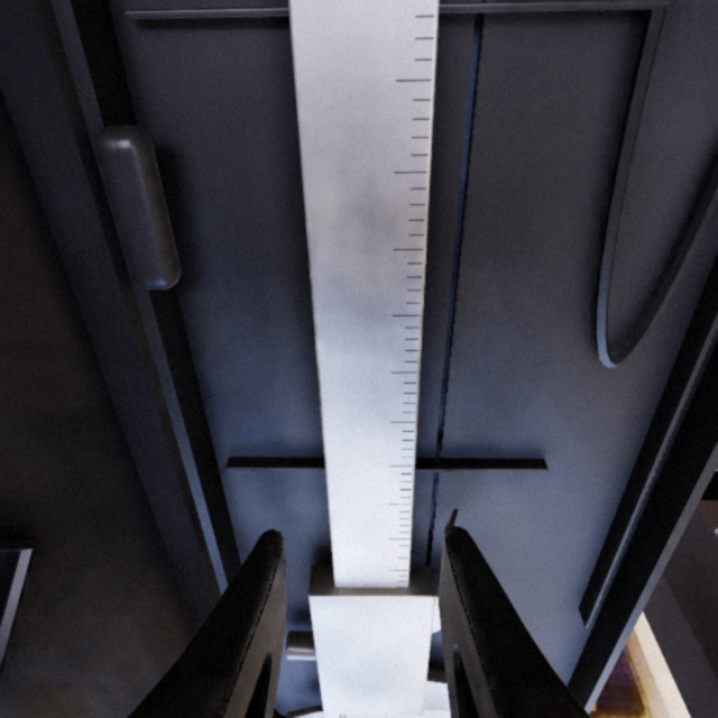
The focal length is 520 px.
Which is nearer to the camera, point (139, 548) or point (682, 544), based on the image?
point (139, 548)

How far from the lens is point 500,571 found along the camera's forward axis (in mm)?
117

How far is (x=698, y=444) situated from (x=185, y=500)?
0.290 feet

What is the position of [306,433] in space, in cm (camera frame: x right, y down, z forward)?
(-1.0, 1.4, 9.5)

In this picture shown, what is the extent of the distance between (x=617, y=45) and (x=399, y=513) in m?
0.079

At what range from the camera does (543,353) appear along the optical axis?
0.084m

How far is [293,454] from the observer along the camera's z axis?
0.099 meters

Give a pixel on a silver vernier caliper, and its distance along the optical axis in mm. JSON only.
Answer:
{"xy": [376, 349], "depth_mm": 78}

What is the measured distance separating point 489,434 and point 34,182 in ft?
0.260

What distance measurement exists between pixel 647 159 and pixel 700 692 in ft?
1.242

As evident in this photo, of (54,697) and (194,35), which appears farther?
(54,697)

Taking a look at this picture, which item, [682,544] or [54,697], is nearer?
[54,697]

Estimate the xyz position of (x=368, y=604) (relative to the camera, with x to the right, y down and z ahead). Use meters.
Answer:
(0.002, 0.053, 0.111)

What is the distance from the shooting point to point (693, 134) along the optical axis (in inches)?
2.58

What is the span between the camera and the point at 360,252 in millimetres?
70

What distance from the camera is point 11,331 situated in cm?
6.4

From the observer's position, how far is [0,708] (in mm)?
74

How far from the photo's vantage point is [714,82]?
62mm
